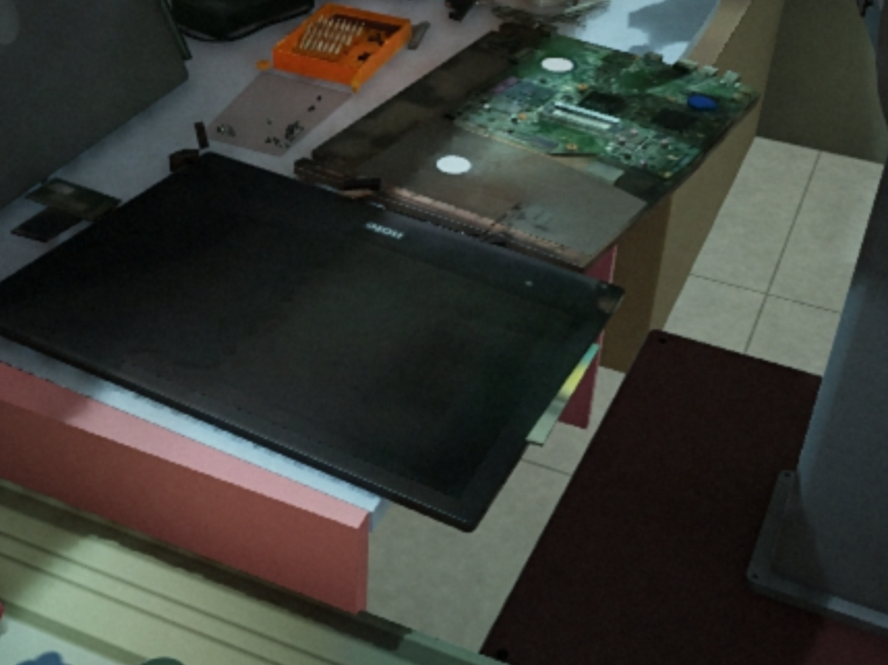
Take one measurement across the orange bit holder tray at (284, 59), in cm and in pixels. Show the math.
True span ~ 9.9 cm
Edges: (286, 35), (390, 57)
Span in the image = sqrt((390 - 286)**2 + (57 - 35)**2) = 106 px
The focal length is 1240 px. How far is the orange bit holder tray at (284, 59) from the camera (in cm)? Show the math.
Depth = focal length * true span / span in the image = 1240 * 9.9 / 106 = 115.8 cm
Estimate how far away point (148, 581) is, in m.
0.728
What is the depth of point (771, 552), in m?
1.232
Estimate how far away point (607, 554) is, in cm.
123.8
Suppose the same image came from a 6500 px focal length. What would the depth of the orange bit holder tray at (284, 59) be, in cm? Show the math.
Depth = focal length * true span / span in the image = 6500 * 9.9 / 106 = 607.1 cm
